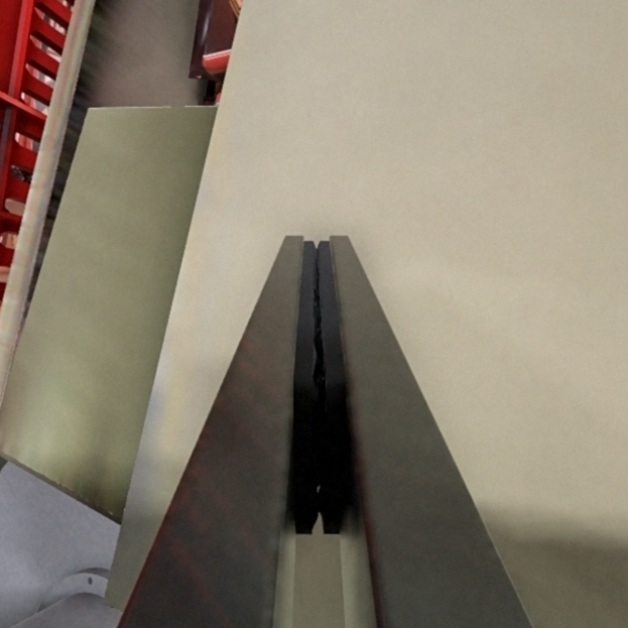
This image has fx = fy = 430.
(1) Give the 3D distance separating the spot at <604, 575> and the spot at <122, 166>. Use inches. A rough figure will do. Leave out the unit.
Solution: 7
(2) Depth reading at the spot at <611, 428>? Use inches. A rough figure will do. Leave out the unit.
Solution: 3
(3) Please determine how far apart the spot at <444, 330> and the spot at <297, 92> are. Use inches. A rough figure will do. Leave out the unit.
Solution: 3
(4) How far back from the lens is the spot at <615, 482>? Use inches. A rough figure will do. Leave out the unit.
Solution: 3
